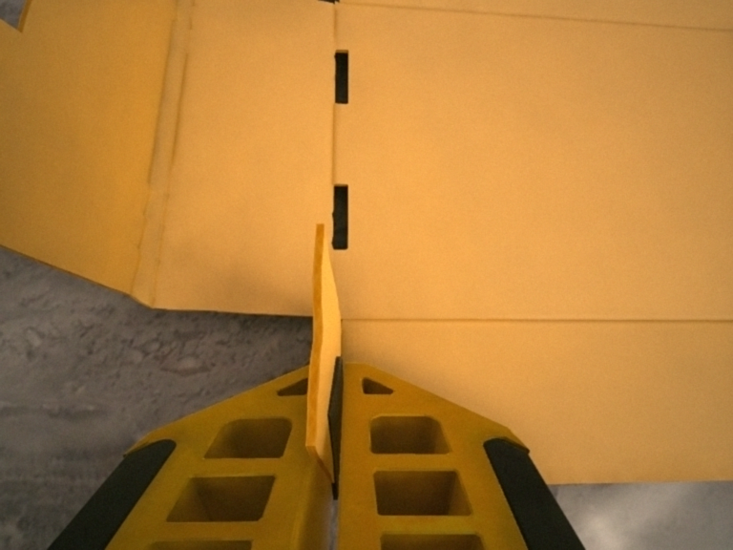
Depth check: which is nearer the camera, the point at (336, 493) or the point at (637, 537)? Return JSON. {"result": "point at (336, 493)"}
Depth check: which is nearer the camera, the point at (361, 304) or the point at (127, 477)? Return JSON. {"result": "point at (127, 477)"}
Depth check: which is nearer the camera, the point at (445, 497) or the point at (2, 329)? Return JSON. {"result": "point at (445, 497)"}
how far between the point at (2, 383) and the point at (361, 304)
Report lengths in cm. Return JSON. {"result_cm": 10.6}
